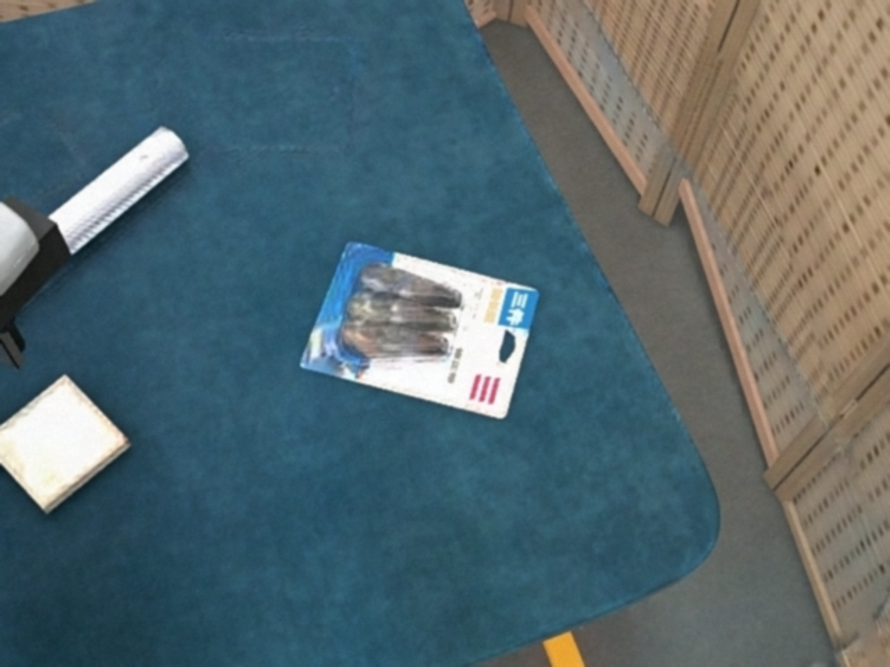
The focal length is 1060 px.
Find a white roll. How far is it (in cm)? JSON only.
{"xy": [146, 173], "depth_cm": 90.6}
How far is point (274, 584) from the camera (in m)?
0.77
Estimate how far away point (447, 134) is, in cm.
97.8
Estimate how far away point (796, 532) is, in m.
1.56
